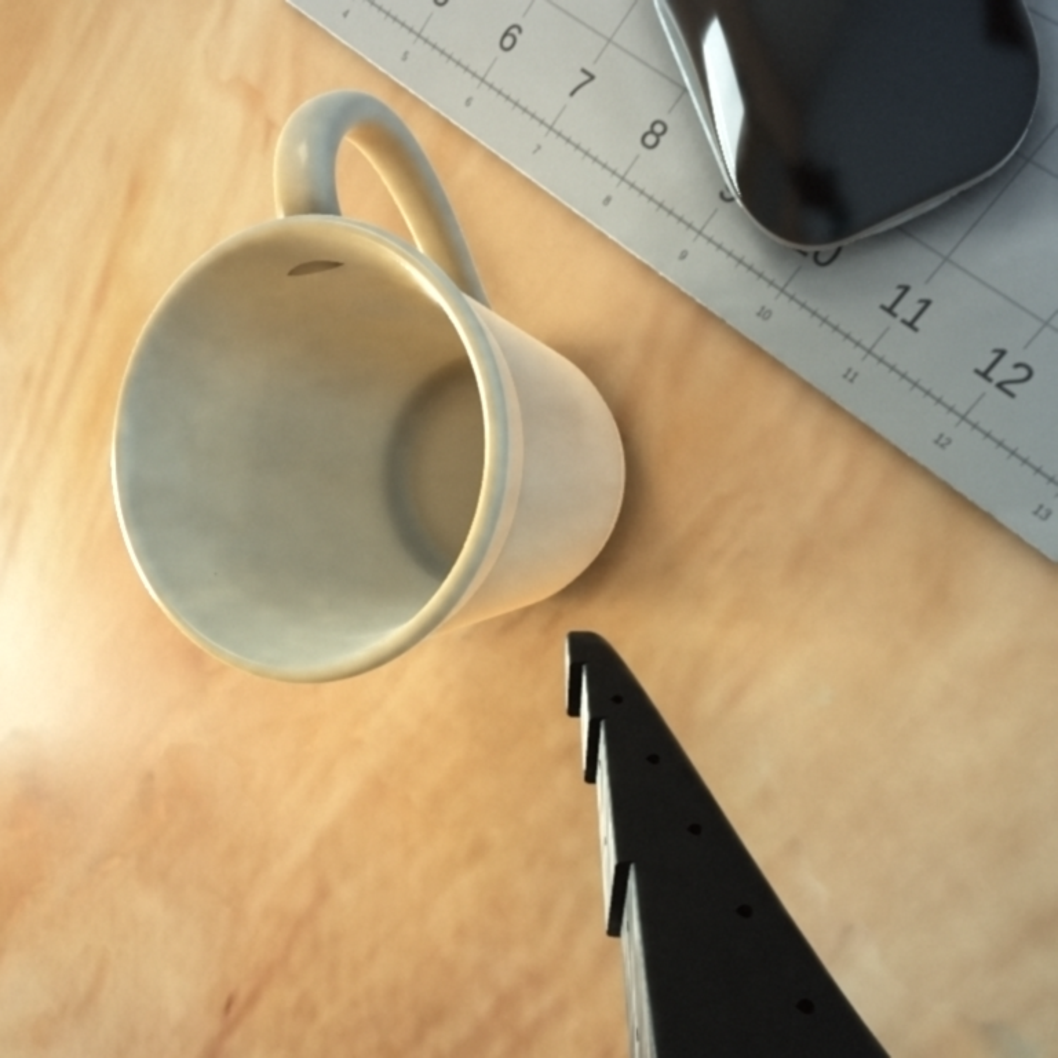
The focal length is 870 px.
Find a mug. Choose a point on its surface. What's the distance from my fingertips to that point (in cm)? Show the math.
Where the fingertips would meet: at (456, 635), depth ~ 12.6 cm
Mug: at (407, 504), depth ~ 24.0 cm
Ahead = object depth - fingertip depth = 24.0 - 12.6 = 11.4 cm
Right of the fingertips ~ -2.3 cm
Down from the fingertips ~ -2.2 cm
Total distance = sqrt(ahead**2 + right**2 + down**2) = sqrt(11.4**2 + (-2.3)**2 + (-2.2)**2) = 11.8 cm
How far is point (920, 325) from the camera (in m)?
0.20
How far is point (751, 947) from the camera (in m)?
0.08
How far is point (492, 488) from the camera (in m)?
0.13
